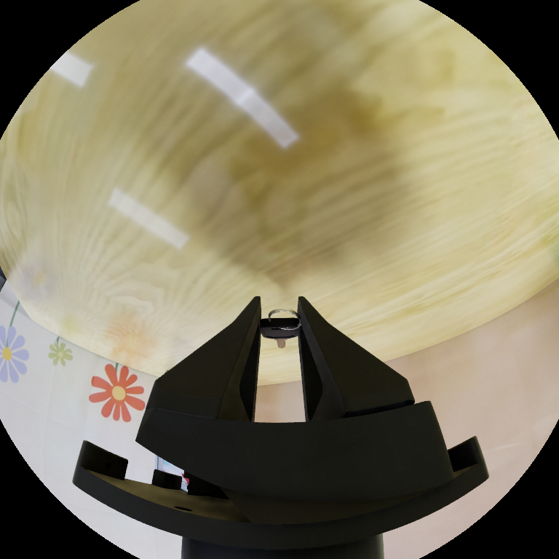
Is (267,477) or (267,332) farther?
(267,332)

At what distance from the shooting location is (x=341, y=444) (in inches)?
1.31

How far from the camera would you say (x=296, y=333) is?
11.4cm

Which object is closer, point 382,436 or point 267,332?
point 382,436

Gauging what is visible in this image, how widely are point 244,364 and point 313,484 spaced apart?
0.145 ft

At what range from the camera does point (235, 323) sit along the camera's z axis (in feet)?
0.26

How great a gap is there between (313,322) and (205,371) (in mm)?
45

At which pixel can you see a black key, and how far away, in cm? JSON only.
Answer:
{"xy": [271, 330], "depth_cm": 11.2}

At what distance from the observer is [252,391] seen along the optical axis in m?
0.09

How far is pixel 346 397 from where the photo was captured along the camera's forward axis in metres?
0.04

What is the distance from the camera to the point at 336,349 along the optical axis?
61 millimetres

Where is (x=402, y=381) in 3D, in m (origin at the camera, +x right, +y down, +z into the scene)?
(0.030, 0.025, 0.043)

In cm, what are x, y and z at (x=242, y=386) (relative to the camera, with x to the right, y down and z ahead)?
(-1.7, 4.9, 8.9)

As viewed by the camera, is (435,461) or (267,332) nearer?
(435,461)

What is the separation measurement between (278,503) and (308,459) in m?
0.01

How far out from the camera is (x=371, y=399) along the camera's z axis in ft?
0.13

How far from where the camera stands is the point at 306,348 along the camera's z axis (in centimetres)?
10.0
